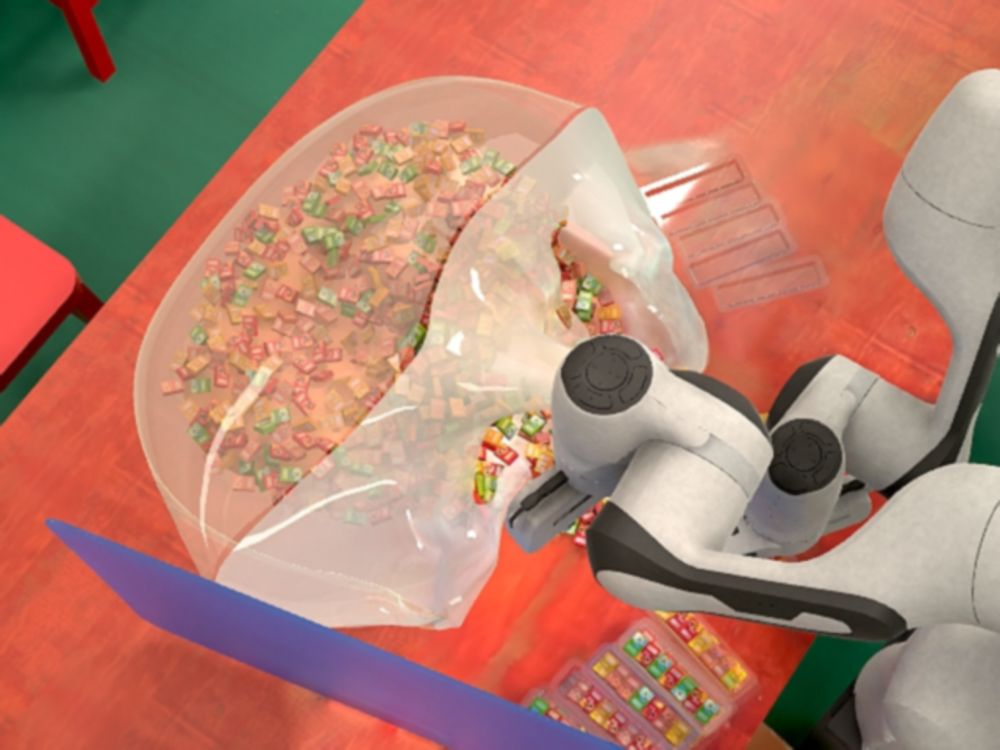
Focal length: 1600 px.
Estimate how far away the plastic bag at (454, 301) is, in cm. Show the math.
True span ≈ 70.3 cm
Edge pixels: (198, 570), (613, 136)
Span in pixels = sqrt((613 - 198)^2 + (570 - 136)^2) = 600 px
Depth = focal length * true span / span in pixels = 1600 * 70.3 / 600 = 187.5 cm
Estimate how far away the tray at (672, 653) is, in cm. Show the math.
True span ≈ 13.8 cm
Edge pixels: (623, 632), (721, 721)
Span in pixels = sqrt((721 - 623)^2 + (721 - 632)^2) = 132 px
Depth = focal length * true span / span in pixels = 1600 * 13.8 / 132 = 167.3 cm
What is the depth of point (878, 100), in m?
2.005
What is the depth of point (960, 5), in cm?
205.3
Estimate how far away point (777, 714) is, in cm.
240.0
